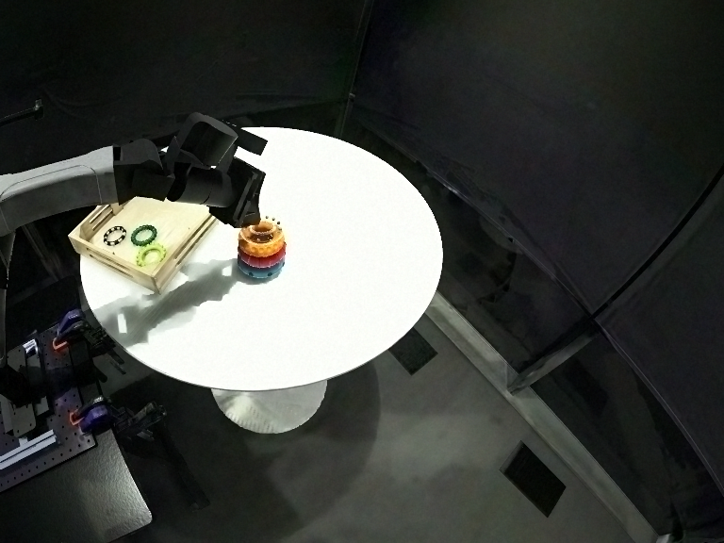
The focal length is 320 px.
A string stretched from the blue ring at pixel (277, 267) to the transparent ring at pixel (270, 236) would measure 0.091 m.
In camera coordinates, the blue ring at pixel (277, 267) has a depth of 0.608 m.
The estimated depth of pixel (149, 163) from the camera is 0.308 m.
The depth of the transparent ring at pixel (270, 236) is 0.533 m.
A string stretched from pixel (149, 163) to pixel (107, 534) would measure 0.614 m.
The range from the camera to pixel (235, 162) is 0.465 m.
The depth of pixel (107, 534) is 0.299 m.
